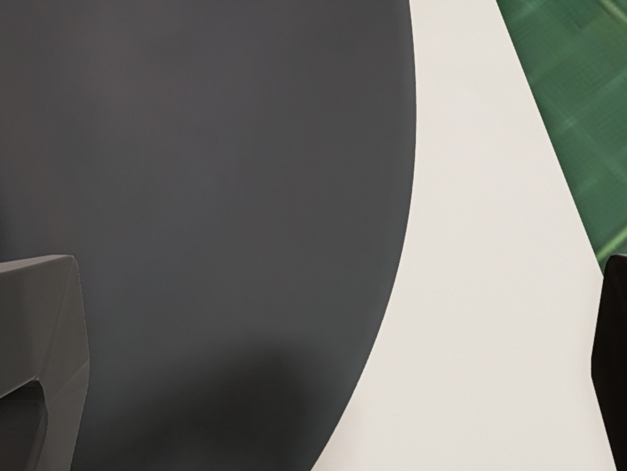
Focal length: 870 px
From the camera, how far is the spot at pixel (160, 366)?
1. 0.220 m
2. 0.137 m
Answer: 2.
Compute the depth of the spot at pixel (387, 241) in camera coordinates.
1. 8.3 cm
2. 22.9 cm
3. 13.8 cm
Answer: 3.
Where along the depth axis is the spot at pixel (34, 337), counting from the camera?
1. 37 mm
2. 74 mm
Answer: 2.
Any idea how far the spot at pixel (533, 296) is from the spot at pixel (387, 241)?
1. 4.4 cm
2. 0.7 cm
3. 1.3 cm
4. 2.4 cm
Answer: 4.
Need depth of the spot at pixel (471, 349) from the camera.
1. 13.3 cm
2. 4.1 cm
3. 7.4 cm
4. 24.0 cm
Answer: 1.
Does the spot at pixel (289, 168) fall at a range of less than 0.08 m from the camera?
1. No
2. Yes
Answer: 1.
